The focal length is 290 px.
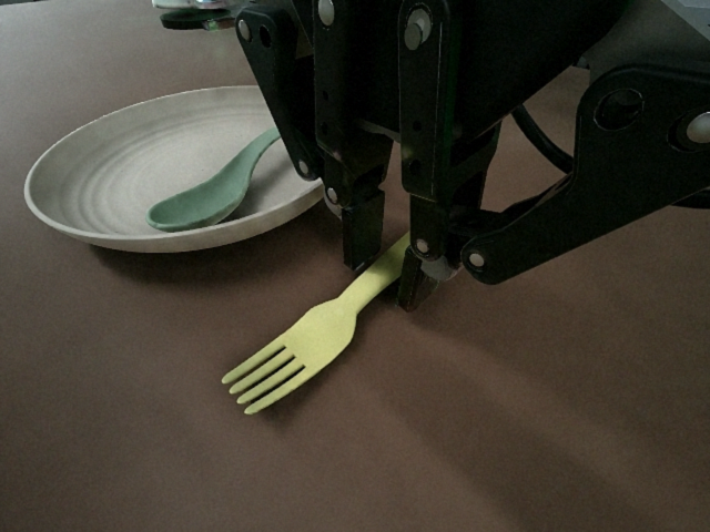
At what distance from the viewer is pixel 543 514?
0.090m

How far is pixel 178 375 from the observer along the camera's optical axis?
120mm

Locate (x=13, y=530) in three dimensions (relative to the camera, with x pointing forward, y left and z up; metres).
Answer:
(0.089, 0.105, -0.081)

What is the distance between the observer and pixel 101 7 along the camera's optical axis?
0.767 metres

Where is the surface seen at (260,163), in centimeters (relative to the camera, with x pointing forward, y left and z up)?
(21.7, 7.1, 7.6)

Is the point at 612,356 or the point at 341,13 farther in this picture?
the point at 612,356

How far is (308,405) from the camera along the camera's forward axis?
112 millimetres

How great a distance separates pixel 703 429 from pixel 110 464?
0.209 metres

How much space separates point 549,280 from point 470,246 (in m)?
0.098

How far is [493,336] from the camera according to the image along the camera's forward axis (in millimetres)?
130

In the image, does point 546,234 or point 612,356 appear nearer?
point 546,234

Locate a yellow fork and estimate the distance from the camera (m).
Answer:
[318, 331], 0.128 m

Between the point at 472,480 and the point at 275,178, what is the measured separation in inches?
7.61

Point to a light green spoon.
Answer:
(193, 210)

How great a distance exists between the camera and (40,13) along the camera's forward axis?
713mm

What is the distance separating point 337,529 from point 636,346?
139 mm

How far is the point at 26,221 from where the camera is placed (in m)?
0.188

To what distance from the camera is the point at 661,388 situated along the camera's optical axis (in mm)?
114

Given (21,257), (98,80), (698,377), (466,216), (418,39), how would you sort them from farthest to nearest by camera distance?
(98,80) > (21,257) > (698,377) > (466,216) > (418,39)
